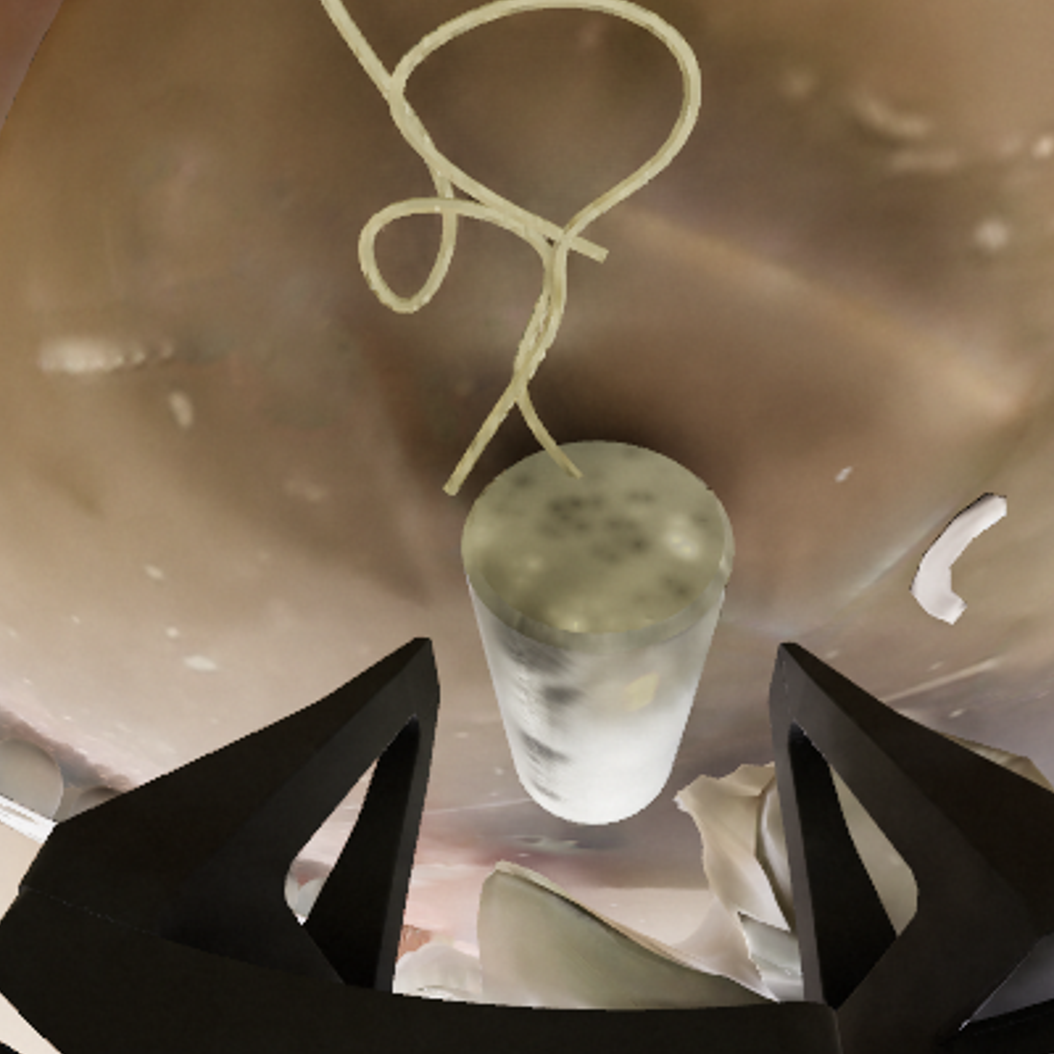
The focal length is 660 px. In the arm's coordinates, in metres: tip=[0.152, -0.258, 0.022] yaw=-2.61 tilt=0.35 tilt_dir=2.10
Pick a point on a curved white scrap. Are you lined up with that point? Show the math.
Curved white scrap: pixel (936, 578)
Where the gripper would land: (605, 612)
Gap right in the picture ≈ 0.063 m
Gap up in the picture ≈ 0.013 m
Picture right, in the arm's axes = (cos(yaw), sin(yaw)) = (cos(-2.61), sin(-2.61)) = (-0.862, -0.507)
Picture up, in the arm's axes = (-sin(yaw), cos(yaw)) = (0.507, -0.862)
Move = gap right * picture right + gap up * picture up = 0.063 * (-0.862, -0.507) + 0.013 * (0.507, -0.862) = (-0.048, -0.043) m
New position = tip + move = (0.152, -0.258) + (-0.048, -0.043) = (0.104, -0.301) m
Length of the move = sqrt((-0.048)^2 + (-0.043)^2) = 0.064 m
Lined up (within 0.02 m)? 0.064 >= 0.02, so no
